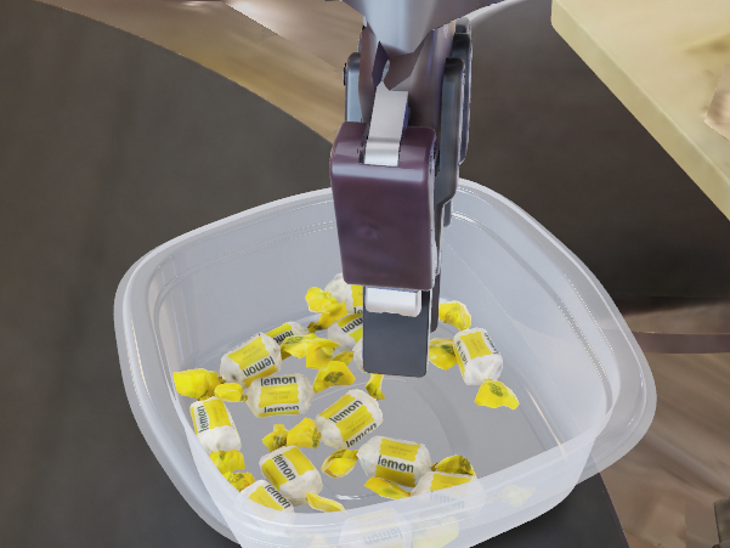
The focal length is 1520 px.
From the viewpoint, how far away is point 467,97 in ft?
1.57

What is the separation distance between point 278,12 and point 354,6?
6.158 feet

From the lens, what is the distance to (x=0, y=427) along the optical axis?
0.58m

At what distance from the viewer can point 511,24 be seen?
1.31 metres

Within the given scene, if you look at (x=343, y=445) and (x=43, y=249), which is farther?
(x=43, y=249)

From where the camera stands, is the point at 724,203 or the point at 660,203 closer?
the point at 724,203

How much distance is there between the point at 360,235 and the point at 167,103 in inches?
13.10

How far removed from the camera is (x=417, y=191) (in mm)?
413

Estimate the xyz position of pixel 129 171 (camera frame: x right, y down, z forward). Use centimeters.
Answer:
(-10.9, -4.7, 70.1)

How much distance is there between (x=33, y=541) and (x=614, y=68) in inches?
15.86

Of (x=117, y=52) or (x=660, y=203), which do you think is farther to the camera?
(x=660, y=203)

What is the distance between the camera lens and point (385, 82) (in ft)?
1.40

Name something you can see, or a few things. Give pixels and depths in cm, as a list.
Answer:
- sweet (411, 456): 54.3 cm

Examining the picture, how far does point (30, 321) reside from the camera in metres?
0.62

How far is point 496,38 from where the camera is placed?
1.29 meters

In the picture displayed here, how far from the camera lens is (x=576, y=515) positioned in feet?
1.76

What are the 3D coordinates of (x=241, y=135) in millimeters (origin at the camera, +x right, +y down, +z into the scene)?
(-59, -66, 721)

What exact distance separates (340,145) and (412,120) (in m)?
0.03
